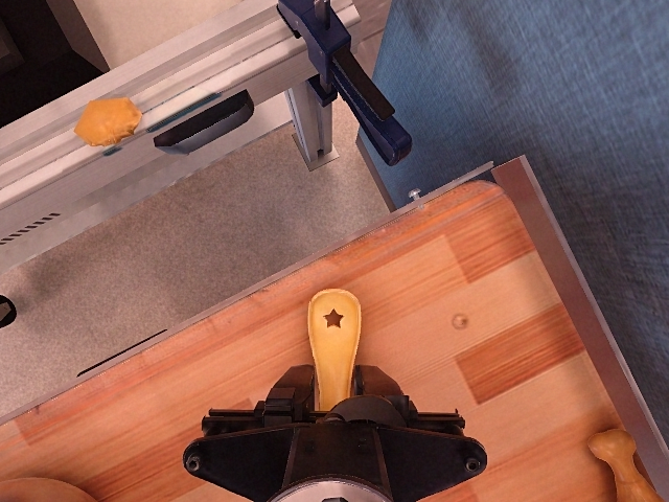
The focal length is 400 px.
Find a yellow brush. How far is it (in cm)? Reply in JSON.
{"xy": [335, 375], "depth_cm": 19.6}
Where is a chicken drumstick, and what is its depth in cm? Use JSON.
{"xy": [621, 440], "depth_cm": 20.1}
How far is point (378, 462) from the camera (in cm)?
11.0
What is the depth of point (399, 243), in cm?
21.1
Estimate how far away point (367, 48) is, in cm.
72.1
